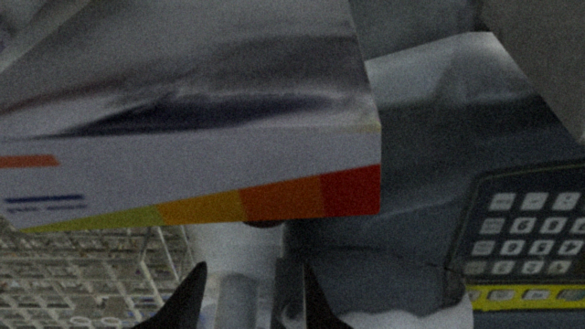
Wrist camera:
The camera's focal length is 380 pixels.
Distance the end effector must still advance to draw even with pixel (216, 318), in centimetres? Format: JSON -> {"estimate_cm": 13.0}
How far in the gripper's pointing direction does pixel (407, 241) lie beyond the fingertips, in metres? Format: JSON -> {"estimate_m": 0.042}
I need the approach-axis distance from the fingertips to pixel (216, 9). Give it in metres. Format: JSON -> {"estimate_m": 0.048}
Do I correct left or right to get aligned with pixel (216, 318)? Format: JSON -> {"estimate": "left"}
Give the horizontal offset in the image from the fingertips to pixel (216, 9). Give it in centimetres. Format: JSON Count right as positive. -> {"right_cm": -1.5}
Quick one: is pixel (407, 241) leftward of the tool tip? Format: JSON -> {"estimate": false}
